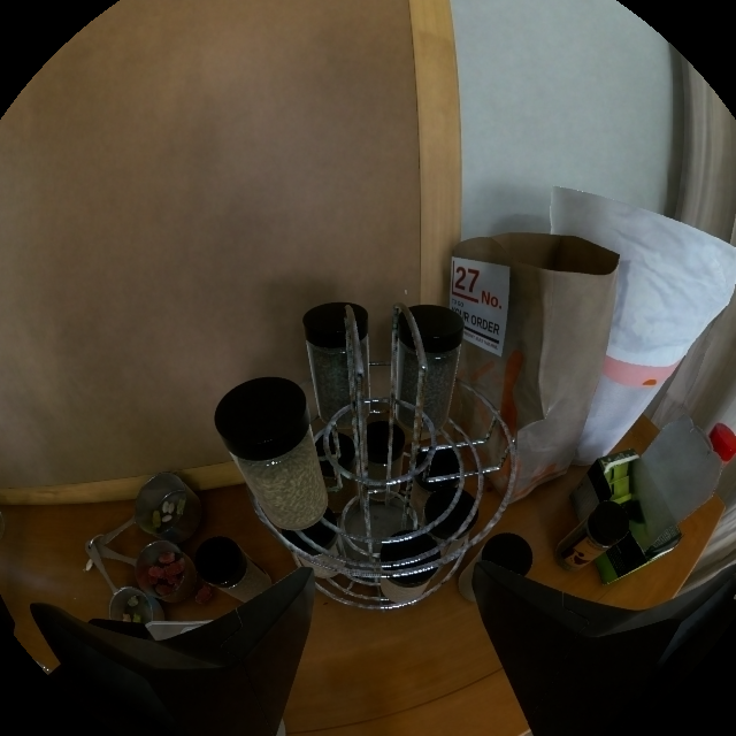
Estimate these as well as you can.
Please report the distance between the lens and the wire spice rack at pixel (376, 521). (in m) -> 0.305 metres
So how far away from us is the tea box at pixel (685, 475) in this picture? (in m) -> 0.172 metres
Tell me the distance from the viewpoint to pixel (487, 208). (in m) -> 0.395 metres
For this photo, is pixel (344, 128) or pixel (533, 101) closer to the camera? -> pixel (344, 128)
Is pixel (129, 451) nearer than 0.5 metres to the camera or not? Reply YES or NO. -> YES
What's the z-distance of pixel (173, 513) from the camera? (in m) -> 0.300 metres
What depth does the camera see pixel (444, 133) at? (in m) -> 0.210 metres
